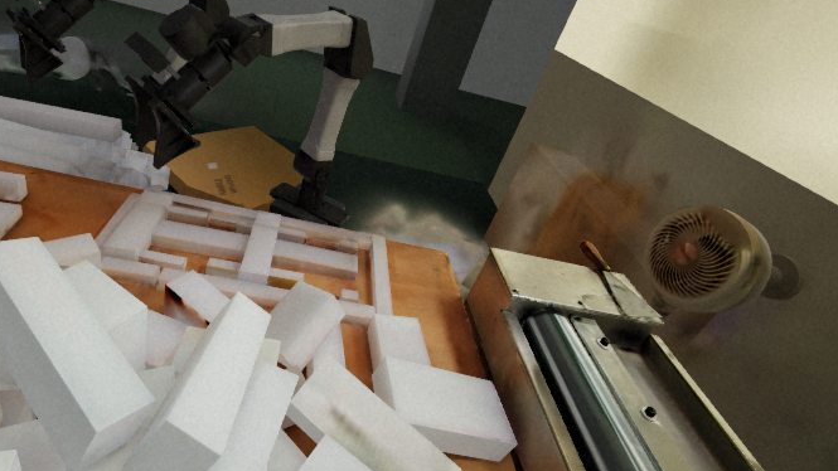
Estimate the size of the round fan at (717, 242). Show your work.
Actual size ≈ 25.4 cm
Edge pixels: (710, 205), (732, 310)
Apparent size = sqrt((732 - 710)^2 + (310 - 205)^2) = 107 px
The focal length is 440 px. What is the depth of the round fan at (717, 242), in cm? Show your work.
Depth = focal length * actual size / apparent size = 440 * 25.4 / 107 = 104.4 cm
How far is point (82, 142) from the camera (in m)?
1.15
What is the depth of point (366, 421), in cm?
50.9
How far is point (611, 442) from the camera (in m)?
0.57
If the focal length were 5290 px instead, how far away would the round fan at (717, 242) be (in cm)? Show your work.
Depth = focal length * actual size / apparent size = 5290 * 25.4 / 107 = 1255.8 cm
